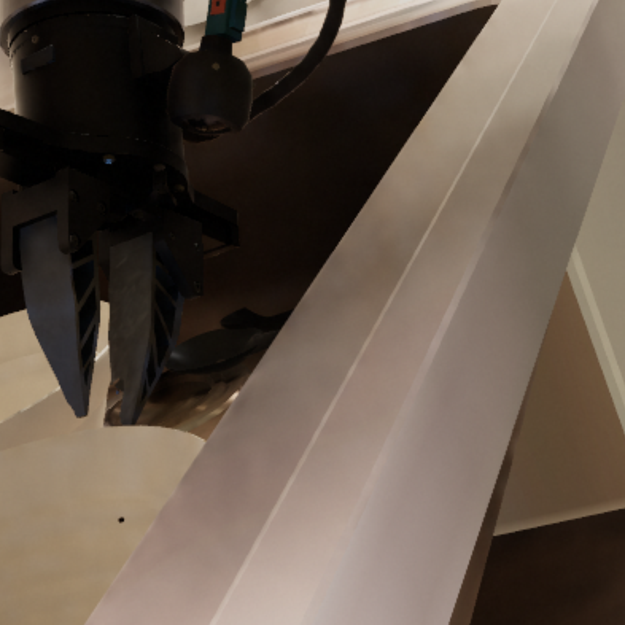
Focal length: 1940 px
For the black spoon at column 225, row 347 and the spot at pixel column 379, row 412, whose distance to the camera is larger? The black spoon at column 225, row 347
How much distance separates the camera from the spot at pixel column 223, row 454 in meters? Approximately 0.521 m
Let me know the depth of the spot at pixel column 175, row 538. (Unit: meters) Approximately 0.476 m
